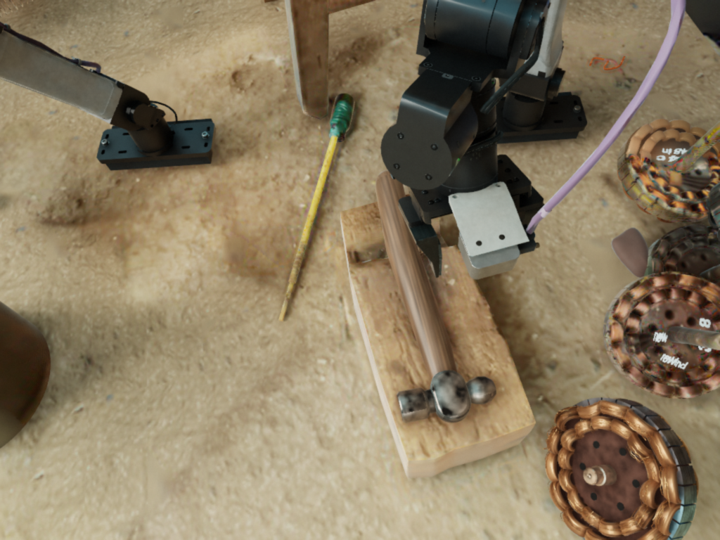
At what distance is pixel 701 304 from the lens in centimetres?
68.5

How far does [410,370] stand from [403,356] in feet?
0.062

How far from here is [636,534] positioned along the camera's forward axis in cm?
56.6

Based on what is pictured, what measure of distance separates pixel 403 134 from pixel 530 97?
491 mm

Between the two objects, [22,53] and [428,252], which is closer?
[428,252]

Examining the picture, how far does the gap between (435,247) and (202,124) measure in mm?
598

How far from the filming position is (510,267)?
463mm

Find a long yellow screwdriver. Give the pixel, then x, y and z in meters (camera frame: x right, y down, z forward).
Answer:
[345, 108], at (-0.025, -0.283, 0.956)

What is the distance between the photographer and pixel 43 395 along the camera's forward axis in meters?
0.786

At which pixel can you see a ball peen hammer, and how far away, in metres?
[420, 304], 0.655 metres

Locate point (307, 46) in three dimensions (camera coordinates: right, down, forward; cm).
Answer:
(-8.3, -35.4, 86.3)

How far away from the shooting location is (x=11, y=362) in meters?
0.727

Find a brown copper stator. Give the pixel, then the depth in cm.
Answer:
(658, 325), 70.0 cm

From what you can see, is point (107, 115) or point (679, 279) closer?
point (679, 279)

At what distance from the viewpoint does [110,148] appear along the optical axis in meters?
0.935

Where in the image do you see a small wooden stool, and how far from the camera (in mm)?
(308, 78), 908 mm

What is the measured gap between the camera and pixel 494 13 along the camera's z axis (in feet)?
1.240

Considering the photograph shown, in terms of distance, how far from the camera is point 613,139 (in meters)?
0.337

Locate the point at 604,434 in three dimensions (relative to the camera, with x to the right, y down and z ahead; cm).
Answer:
(27.5, 18.5, 61.2)

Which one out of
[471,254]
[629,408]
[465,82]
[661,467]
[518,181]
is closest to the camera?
[465,82]

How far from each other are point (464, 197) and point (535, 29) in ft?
0.483
